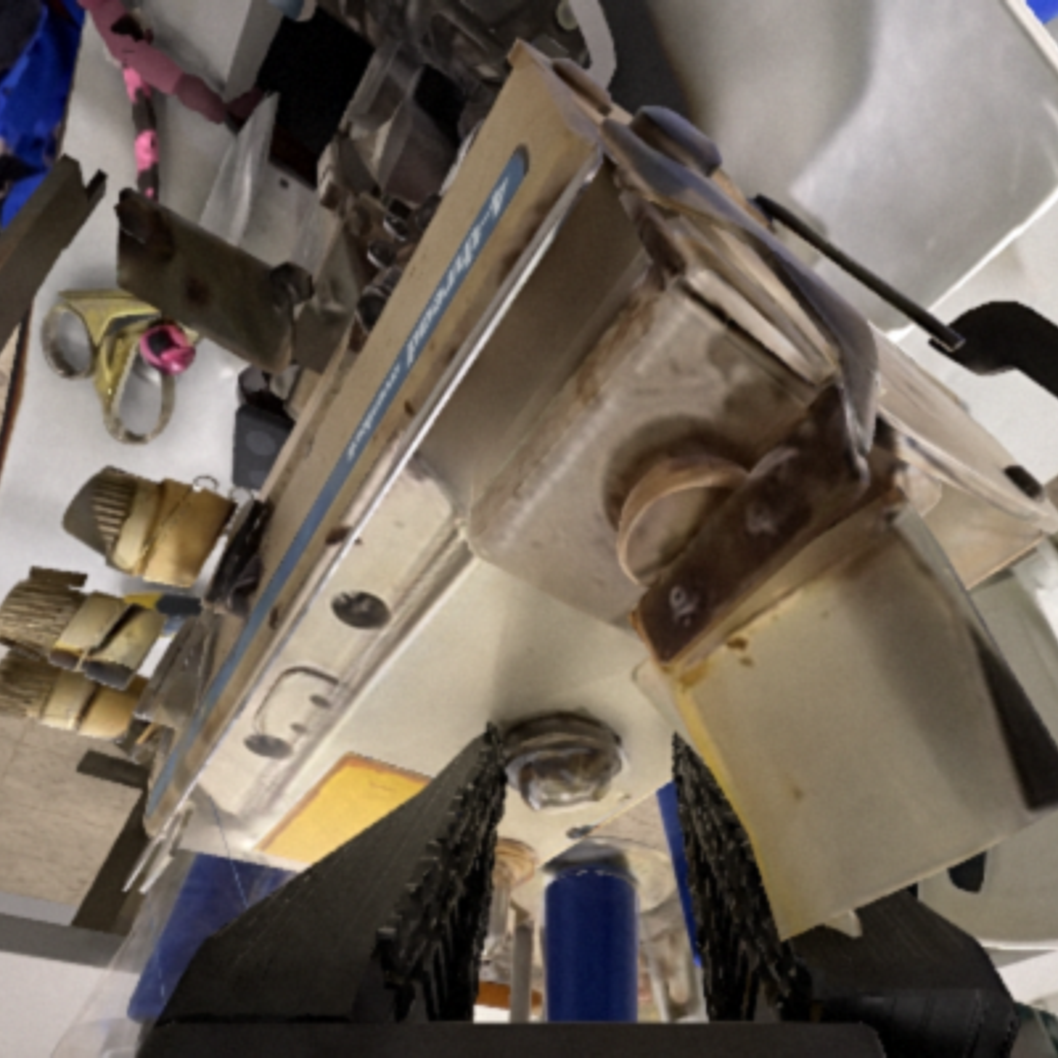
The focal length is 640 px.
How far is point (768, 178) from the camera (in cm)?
19.2
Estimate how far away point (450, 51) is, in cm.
16.3
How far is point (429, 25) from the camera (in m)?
0.16
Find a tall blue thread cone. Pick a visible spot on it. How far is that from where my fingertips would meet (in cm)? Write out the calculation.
Where the fingertips would meet: at (590, 750), depth: about 14.3 cm
Tall blue thread cone: at (607, 945), depth: about 44.5 cm
Ahead = object depth - fingertip depth = 44.5 - 14.3 = 30.2 cm
Right of the fingertips: about 1.2 cm
Down from the fingertips: about 23.9 cm
Distance = sqrt(ahead^2 + right^2 + down^2) = sqrt(30.2^2 + 1.2^2 + 23.9^2) = 38.5 cm
